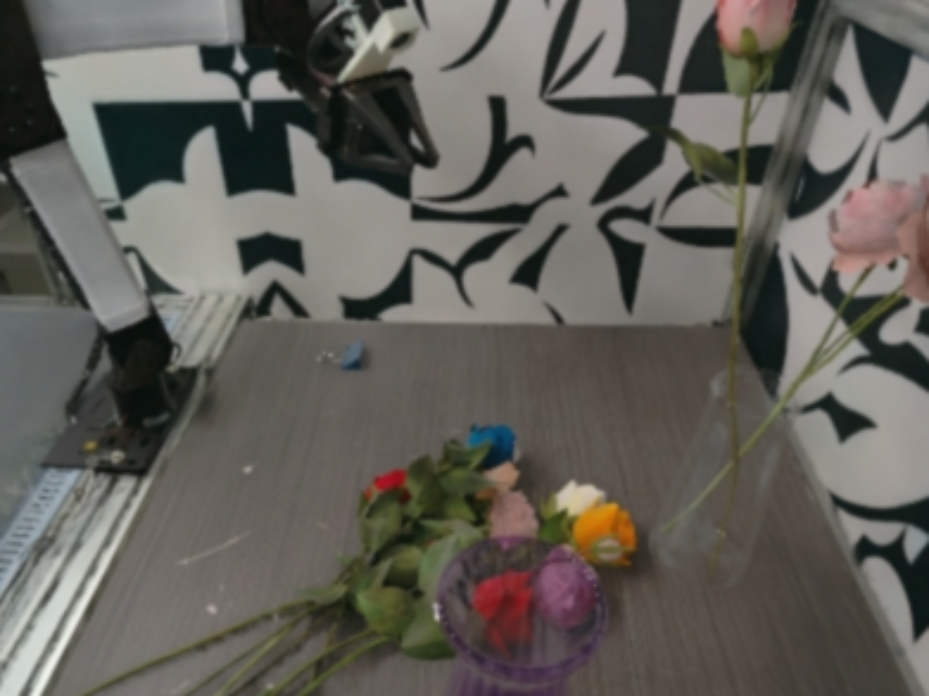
How do the clear vase seen at (716,526) and the pink flower seen at (754,55) compare, which is closer to the camera?
It looks like the pink flower is nearer.
How long is the clear vase seen at (716,526) physically?
I'd say 20.6 centimetres.
